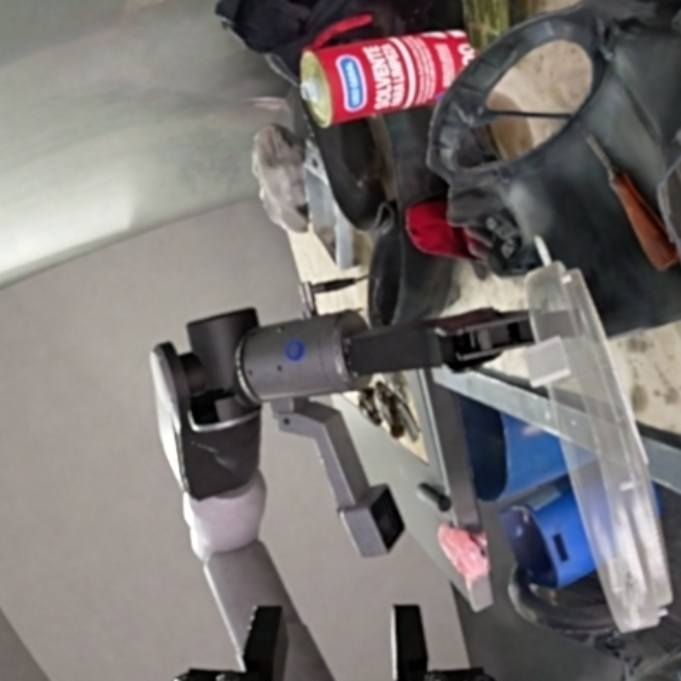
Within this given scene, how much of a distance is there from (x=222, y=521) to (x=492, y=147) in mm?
520

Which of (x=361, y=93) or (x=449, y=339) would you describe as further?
(x=361, y=93)

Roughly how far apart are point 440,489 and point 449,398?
233 mm

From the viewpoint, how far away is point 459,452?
1.03m

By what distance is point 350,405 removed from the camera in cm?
176.8

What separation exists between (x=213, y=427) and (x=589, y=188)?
0.38 metres

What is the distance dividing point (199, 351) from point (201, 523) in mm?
244

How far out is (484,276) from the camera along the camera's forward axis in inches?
27.29

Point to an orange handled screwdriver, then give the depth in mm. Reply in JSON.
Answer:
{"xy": [649, 236], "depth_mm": 381}

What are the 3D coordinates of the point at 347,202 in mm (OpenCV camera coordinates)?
(11, -236, 901)

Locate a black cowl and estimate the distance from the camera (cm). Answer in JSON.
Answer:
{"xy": [670, 73], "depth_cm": 29.2}

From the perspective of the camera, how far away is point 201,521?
542mm

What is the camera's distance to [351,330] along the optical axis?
14.16 inches

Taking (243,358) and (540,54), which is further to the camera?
(540,54)

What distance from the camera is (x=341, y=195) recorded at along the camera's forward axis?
90.4 cm

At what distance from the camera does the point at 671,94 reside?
0.975ft

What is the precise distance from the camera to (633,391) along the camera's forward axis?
470mm

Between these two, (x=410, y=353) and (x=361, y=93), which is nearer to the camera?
(x=410, y=353)

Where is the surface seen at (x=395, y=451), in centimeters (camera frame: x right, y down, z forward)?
(14.5, 28.9, 137.9)
